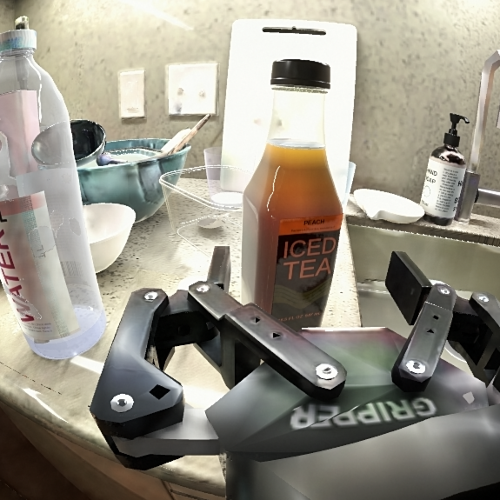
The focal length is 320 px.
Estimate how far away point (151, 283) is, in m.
0.34
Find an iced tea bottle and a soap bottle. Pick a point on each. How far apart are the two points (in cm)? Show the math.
Iced tea bottle: at (281, 195), depth ≈ 19.3 cm
Soap bottle: at (440, 178), depth ≈ 49.3 cm
Offset across the image ≈ 33.5 cm
Depth offset = 49.3 - 19.3 = 30.0 cm
Straight-line distance = √(offset across the image² + depth offset²) = √(33.5² + 30.0²) = 45.0 cm
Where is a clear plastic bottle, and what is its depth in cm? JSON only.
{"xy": [25, 224], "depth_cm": 16.7}
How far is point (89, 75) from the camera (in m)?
0.64
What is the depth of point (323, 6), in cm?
49.3
